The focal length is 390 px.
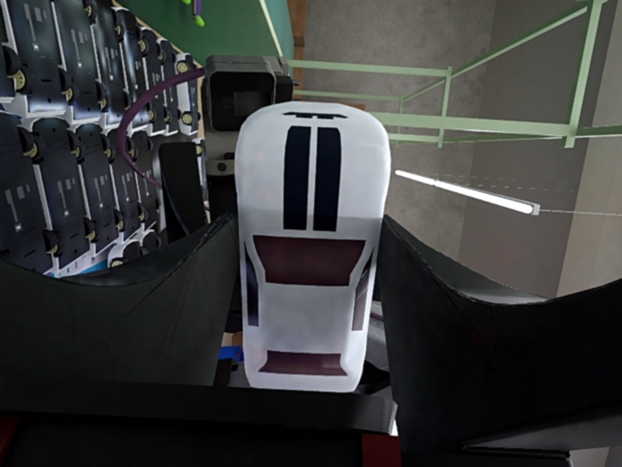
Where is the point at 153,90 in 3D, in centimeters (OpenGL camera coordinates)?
(-11.4, 10.3, -28.2)

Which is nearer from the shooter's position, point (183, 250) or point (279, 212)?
point (183, 250)

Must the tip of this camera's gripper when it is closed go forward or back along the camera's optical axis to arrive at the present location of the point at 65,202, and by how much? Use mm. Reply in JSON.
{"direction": "forward", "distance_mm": 189}

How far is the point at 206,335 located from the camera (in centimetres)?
11.4

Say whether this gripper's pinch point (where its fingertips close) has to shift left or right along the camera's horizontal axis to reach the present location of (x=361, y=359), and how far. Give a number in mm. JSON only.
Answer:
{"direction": "right", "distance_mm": 23}

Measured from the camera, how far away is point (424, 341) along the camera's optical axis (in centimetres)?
9.1

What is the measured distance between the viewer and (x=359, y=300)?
5.69 inches

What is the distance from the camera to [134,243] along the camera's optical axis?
47.7 cm

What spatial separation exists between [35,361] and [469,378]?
6.4cm

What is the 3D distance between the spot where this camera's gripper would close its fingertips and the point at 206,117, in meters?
0.16

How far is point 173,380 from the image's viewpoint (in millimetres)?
90

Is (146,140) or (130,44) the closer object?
(130,44)

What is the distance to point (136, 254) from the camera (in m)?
0.48

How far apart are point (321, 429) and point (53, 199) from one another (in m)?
0.36

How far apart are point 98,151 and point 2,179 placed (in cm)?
12.6

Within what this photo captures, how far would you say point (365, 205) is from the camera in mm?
135

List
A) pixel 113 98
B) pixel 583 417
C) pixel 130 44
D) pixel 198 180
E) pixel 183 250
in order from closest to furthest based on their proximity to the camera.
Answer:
pixel 583 417 < pixel 183 250 < pixel 198 180 < pixel 113 98 < pixel 130 44

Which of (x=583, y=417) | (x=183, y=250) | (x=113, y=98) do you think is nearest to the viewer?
(x=583, y=417)

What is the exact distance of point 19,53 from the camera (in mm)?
271

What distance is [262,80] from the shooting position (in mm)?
240

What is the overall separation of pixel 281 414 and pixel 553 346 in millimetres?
35

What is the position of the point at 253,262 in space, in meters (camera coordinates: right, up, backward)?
(-0.021, -0.010, -0.141)

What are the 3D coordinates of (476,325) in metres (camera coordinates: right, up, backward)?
(0.028, -0.015, -0.065)

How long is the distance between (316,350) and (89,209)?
31.4 centimetres

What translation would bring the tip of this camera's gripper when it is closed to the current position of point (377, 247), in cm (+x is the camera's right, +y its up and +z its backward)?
(2.5, -1.5, 0.0)

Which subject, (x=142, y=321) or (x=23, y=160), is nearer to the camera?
(x=142, y=321)
